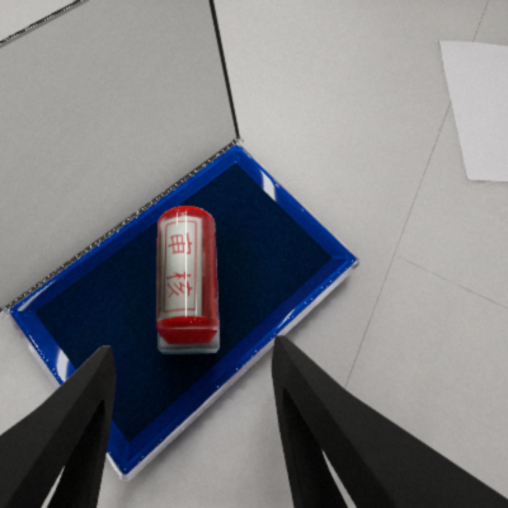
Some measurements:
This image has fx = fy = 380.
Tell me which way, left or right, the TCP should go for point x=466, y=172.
right

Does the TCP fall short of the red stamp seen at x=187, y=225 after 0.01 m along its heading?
yes

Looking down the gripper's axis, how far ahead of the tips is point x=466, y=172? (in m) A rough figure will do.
approx. 0.12 m

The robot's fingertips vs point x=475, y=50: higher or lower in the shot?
lower

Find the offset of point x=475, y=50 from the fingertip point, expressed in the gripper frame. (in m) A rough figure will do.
0.18 m right, then 0.08 m up, then 0.18 m forward

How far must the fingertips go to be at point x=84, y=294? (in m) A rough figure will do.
approx. 0.07 m

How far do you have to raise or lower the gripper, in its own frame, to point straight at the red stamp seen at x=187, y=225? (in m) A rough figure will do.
0.03 m up

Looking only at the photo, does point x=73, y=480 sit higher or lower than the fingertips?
lower

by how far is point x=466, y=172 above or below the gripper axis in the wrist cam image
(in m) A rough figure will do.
0.02 m up

